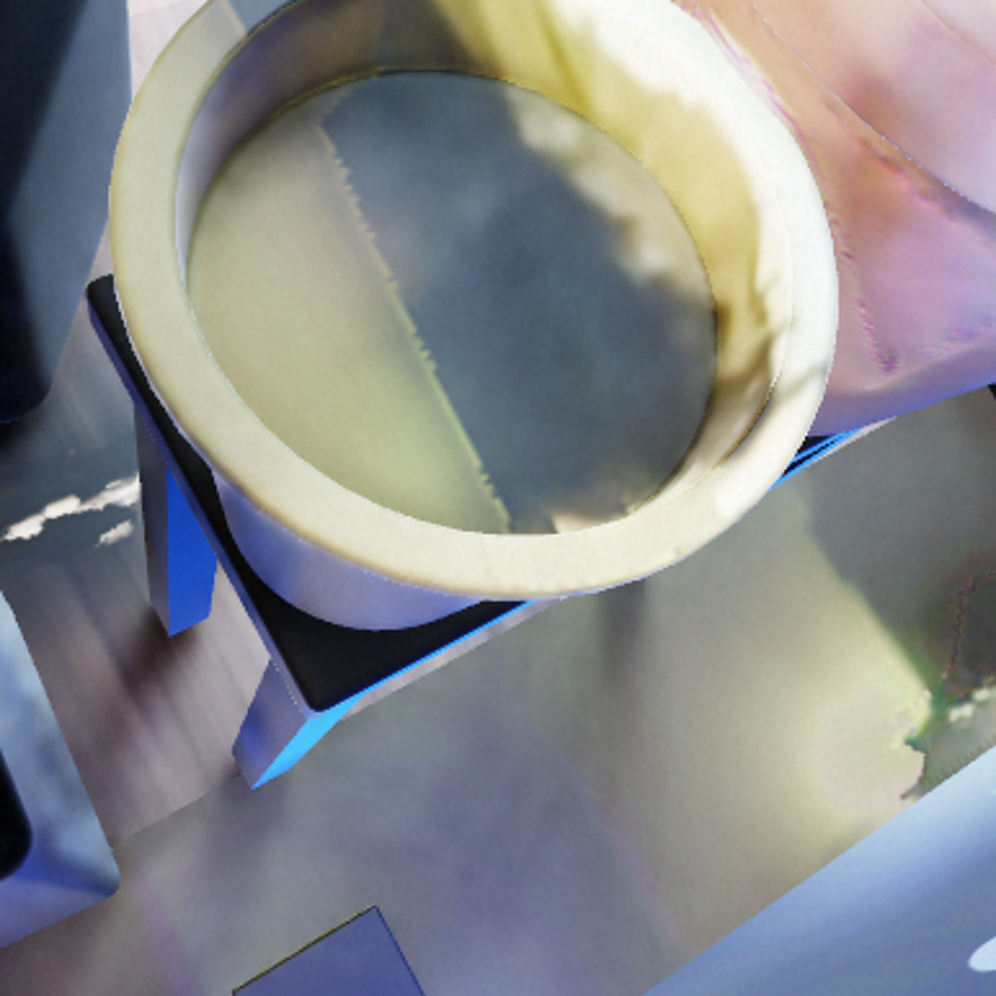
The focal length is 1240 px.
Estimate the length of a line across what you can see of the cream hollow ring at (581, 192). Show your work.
Physical span ≈ 12.4 cm
Opposite edges: (118, 305), (838, 305)
Span in pixels = 838 − 118 = 720 px
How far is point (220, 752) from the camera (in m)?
0.710
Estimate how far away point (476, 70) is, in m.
0.251
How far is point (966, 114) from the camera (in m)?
0.193
